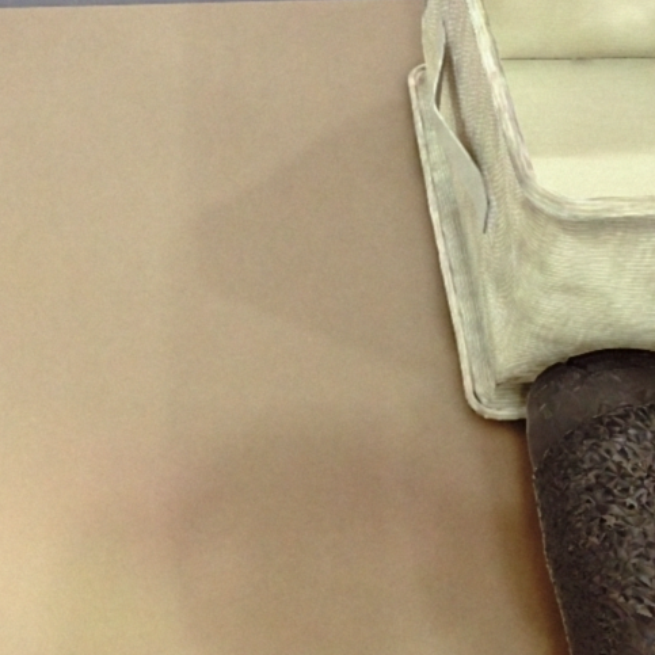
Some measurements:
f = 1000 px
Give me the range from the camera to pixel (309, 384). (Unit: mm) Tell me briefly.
It's 451 mm away.
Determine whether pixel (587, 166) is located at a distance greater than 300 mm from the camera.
yes
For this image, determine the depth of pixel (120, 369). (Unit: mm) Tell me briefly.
Maybe 452 mm.
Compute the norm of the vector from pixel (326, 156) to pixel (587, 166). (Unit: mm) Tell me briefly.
roughly 133 mm
